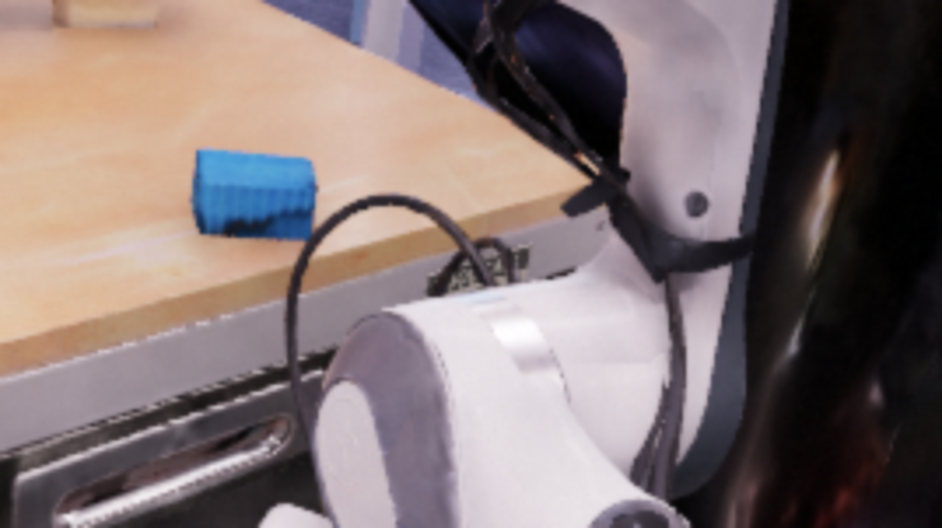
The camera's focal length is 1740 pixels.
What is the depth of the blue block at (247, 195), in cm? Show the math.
Real span ≈ 6.4 cm
Opposite edges: (193, 190), (314, 202)
Span in pixels = sqrt((314 - 193)^2 + (202 - 190)^2) = 122 px
Depth = focal length * real span / span in pixels = 1740 * 6.4 / 122 = 91.3 cm
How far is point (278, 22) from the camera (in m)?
1.261
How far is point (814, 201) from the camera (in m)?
1.755
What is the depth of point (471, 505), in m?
0.624
